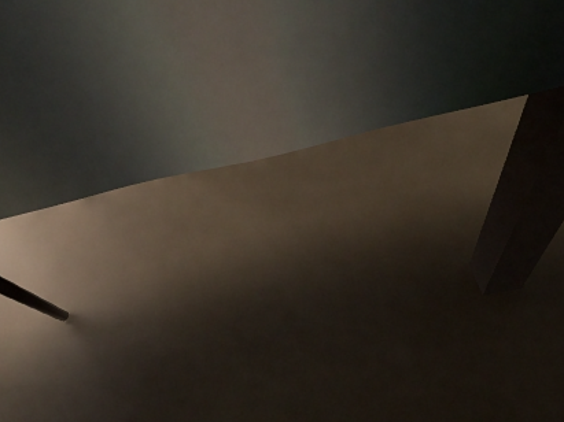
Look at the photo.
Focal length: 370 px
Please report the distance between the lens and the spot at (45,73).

I'd say 22.6 cm.

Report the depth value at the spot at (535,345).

Approximately 65.8 cm.

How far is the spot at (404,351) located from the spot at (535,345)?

About 22.3 cm, straight-line.

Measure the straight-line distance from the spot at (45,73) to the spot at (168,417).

Roughly 69.8 cm.

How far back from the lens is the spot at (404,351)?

Roughly 69.8 cm from the viewpoint.

